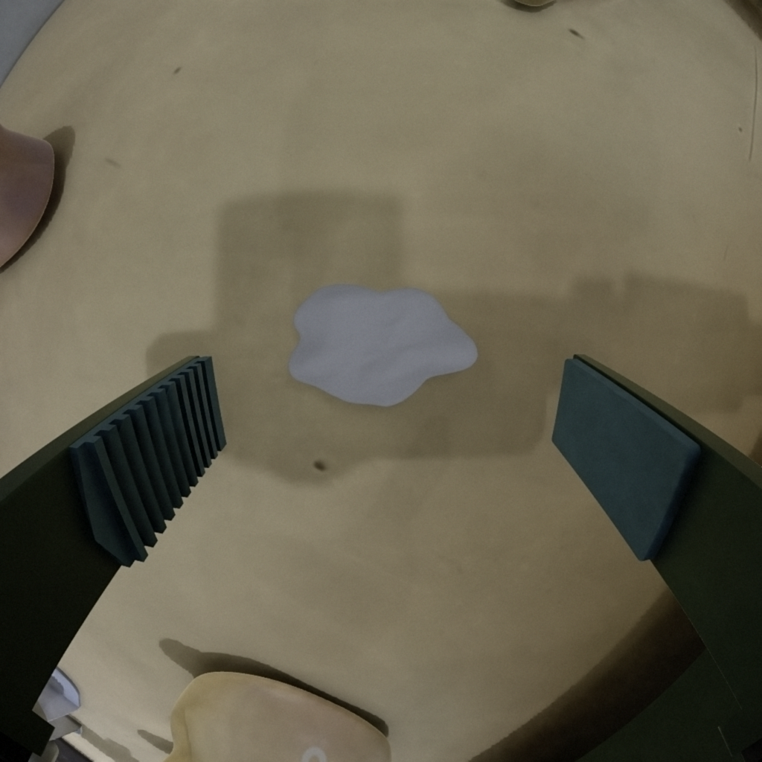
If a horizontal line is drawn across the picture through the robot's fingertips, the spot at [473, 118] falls above it.
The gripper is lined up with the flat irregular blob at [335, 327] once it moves 1.7 centimetres to the left and 1.0 centimetres up.
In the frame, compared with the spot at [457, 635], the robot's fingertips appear higher.
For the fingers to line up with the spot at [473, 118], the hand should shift 3.7 centimetres to the right.
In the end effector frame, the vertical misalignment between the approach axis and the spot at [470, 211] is 5.2 centimetres up.
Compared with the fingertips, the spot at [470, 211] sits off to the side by 3.3 centimetres to the right.
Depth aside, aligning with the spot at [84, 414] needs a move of 15.2 centimetres to the left and 3.1 centimetres down.
